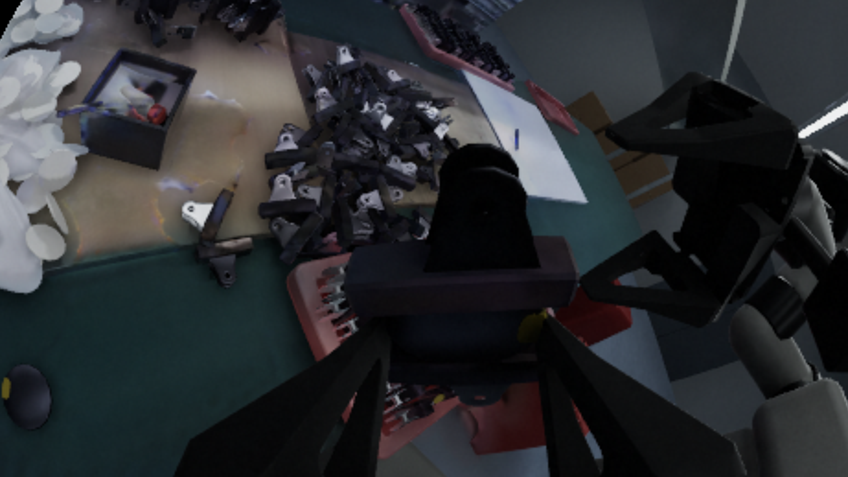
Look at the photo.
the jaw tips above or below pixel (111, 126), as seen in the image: below
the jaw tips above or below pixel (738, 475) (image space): above
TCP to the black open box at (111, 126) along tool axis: 12.7 centimeters
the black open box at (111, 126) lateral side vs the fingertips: left
